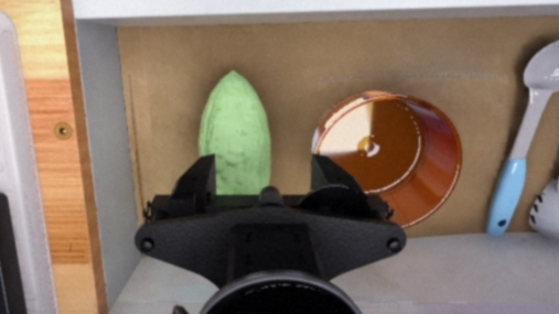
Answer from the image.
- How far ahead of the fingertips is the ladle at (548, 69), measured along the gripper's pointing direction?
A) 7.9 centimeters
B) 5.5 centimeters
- B)
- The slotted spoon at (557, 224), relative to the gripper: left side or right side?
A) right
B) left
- A)
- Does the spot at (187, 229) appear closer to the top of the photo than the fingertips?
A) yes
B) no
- B)
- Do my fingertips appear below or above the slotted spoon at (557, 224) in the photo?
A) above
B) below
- A)
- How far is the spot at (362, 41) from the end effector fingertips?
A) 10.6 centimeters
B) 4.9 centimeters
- A)
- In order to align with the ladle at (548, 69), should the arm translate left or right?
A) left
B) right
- B)
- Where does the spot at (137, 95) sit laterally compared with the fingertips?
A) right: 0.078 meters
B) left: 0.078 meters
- B)
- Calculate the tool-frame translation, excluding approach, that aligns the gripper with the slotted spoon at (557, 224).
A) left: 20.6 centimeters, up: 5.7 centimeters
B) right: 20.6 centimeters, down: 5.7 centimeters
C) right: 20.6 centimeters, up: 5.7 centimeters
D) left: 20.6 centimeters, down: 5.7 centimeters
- B)
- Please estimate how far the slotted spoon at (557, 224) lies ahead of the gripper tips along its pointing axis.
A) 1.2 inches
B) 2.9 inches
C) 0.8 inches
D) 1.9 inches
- D)
